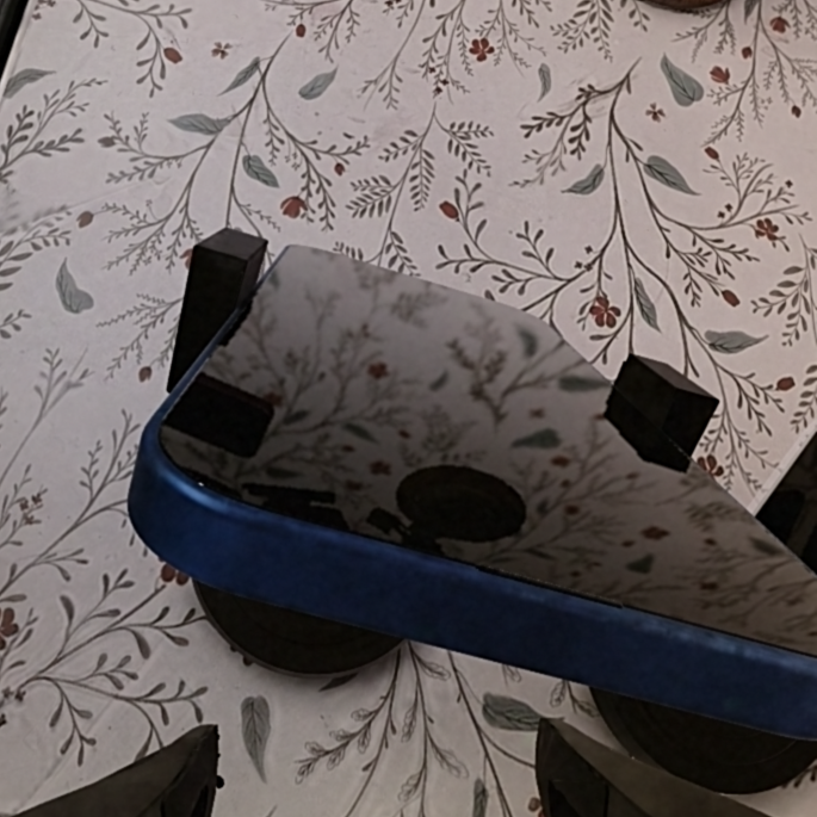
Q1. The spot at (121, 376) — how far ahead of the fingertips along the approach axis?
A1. approx. 0.180 m

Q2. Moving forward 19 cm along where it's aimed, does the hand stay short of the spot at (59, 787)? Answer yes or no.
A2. no

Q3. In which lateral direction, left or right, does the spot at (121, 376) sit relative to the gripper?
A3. left

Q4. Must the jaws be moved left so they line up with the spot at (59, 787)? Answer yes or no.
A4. yes

